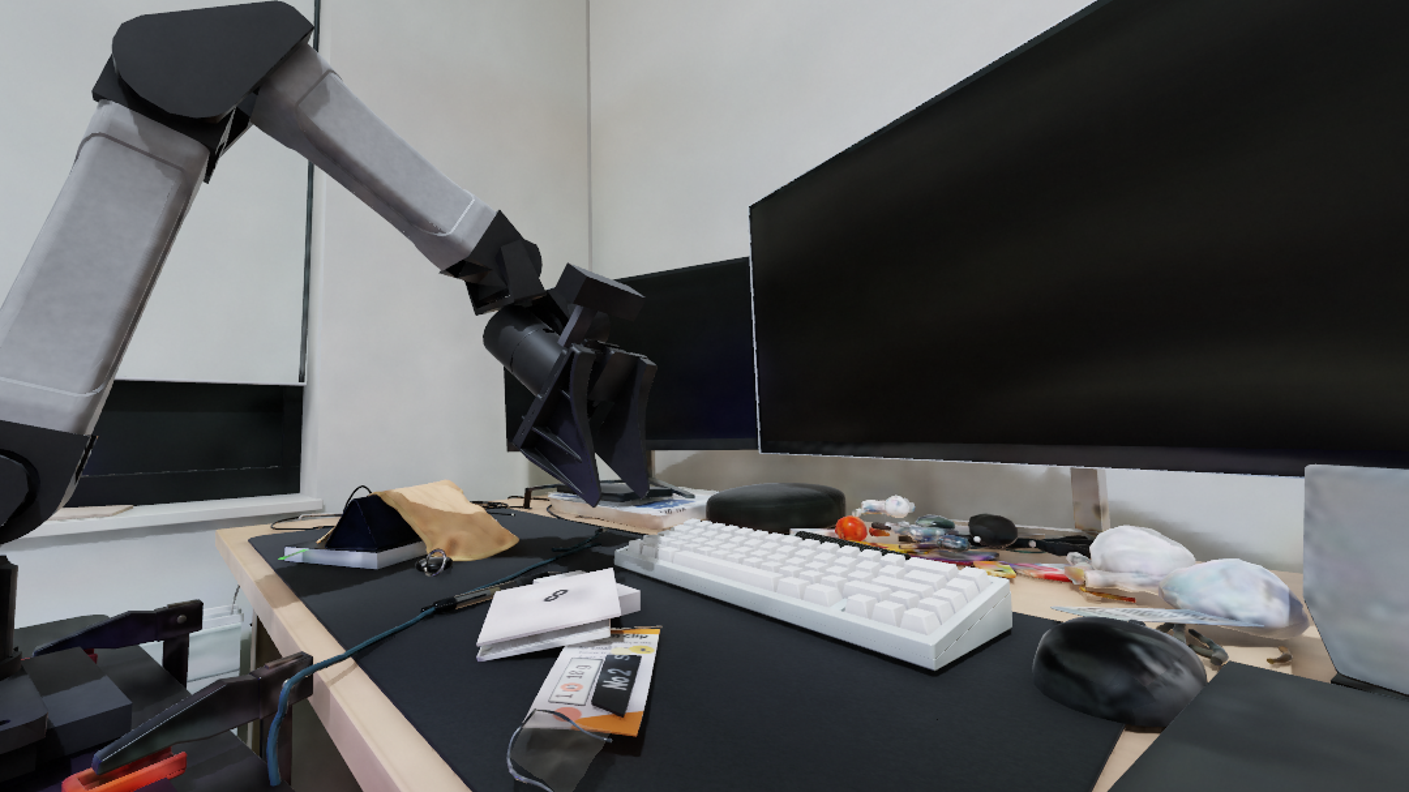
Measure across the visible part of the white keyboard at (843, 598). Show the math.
Real size ≈ 32.6 cm
Edges: (614, 558), (1008, 628)
Apparent size = sqrt((1008 - 614)^2 + (628 - 558)^2) = 400 px
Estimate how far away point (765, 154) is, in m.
1.162
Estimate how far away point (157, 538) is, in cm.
93.2
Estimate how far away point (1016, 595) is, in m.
0.477
